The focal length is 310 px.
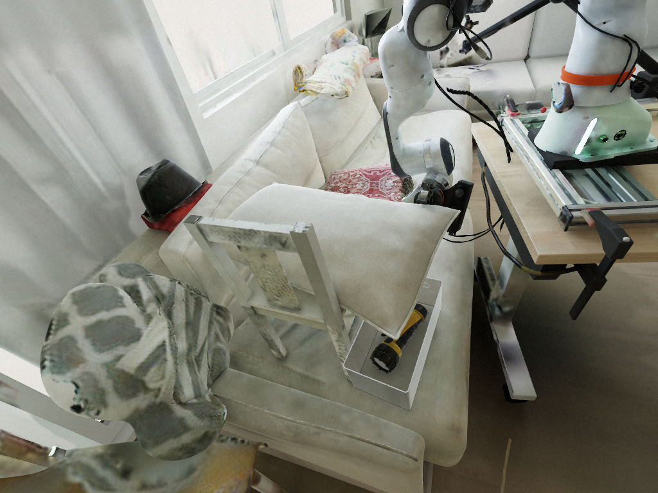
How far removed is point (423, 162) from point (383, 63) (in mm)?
307

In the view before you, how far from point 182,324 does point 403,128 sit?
5.744 feet

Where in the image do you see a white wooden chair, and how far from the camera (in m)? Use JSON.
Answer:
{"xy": [249, 235], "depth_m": 0.534}

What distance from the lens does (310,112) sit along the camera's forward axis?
4.983 ft

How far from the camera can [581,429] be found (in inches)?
38.76

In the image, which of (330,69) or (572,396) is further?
(330,69)

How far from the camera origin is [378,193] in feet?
4.063

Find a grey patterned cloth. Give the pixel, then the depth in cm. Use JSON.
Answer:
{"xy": [191, 352], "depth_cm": 64.5}

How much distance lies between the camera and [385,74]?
713mm

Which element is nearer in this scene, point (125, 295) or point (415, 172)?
point (125, 295)

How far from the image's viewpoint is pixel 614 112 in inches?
24.62

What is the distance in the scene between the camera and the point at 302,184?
4.214ft

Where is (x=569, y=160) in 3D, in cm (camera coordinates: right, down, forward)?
(52.7, -18.9, 67.8)

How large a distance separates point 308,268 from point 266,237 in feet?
0.294

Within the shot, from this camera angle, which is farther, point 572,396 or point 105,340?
point 572,396

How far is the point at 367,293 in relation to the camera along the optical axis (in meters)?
0.600

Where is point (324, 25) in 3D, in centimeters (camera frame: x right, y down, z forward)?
(-3.3, -150.7, 210.5)

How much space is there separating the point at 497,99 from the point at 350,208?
1.924 metres

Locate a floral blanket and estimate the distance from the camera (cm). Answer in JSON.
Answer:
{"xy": [333, 71], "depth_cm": 159.8}

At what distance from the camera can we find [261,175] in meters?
1.061
